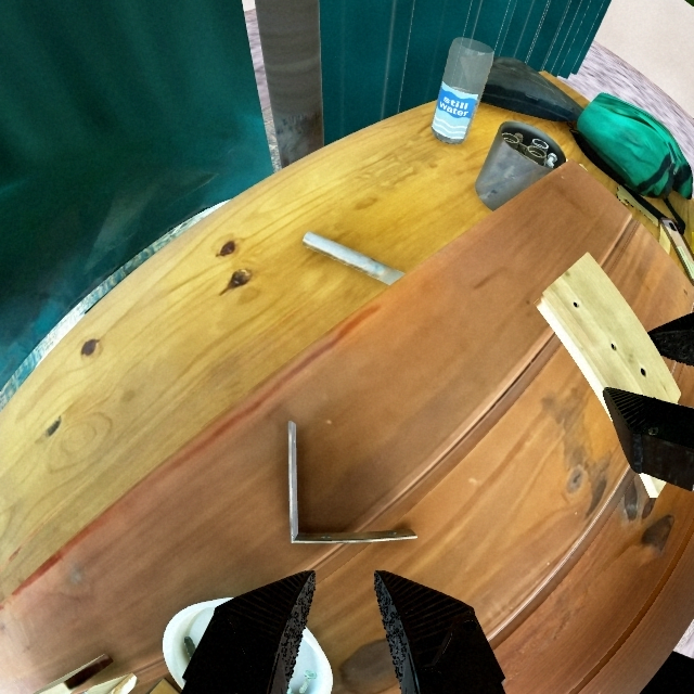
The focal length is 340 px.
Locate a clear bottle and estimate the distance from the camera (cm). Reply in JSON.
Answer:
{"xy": [467, 75], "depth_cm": 36.5}

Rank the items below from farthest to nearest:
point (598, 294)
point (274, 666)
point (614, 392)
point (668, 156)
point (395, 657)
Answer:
point (668, 156)
point (598, 294)
point (614, 392)
point (395, 657)
point (274, 666)

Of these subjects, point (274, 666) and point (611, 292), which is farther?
point (611, 292)

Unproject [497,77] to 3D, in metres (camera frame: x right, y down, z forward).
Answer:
(0.322, -0.578, 0.513)

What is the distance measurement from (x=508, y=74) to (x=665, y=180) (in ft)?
1.517

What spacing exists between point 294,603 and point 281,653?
0.023 m

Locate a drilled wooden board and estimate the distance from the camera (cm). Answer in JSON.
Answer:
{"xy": [591, 376], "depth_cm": 16.1}

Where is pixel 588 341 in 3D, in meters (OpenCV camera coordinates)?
(0.137, -0.003, 0.158)

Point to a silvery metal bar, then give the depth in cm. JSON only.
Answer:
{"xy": [315, 243], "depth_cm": 40.7}

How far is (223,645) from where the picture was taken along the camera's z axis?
0.224 ft

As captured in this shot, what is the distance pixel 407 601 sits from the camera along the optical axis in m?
0.099

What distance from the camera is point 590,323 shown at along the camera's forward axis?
6.30 inches

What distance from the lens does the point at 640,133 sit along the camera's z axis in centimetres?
42.7

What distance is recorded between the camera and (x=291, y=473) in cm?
16.5

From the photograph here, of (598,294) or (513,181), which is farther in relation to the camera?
(513,181)

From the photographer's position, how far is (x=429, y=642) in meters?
0.076

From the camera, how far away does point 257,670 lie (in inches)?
2.37

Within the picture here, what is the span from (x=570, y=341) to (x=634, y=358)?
0.049 m

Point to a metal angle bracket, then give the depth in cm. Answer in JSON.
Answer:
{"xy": [294, 527], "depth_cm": 15.8}

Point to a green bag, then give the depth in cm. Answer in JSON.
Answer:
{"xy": [620, 123], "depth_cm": 45.9}

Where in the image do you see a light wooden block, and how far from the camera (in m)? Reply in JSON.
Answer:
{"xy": [581, 300], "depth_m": 0.164}

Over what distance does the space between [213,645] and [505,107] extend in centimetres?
87.2

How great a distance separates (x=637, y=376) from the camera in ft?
0.493
